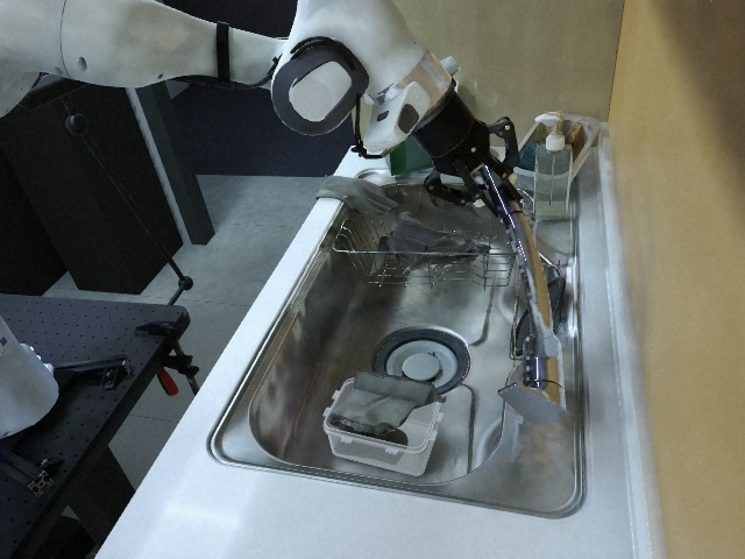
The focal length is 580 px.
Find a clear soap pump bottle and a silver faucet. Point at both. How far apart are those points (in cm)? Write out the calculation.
Clear soap pump bottle: pixel (546, 181), depth ≈ 110.7 cm
Silver faucet: pixel (539, 366), depth ≈ 74.0 cm
Gap across the image ≈ 32.1 cm
Depth gap = 110.7 - 74.0 = 36.7 cm
Distance = √(gap across the image² + depth gap²) = √(32.1² + 36.7²) = 48.8 cm
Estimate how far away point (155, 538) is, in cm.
70.1
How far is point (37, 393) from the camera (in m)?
0.99
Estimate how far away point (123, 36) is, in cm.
60.5
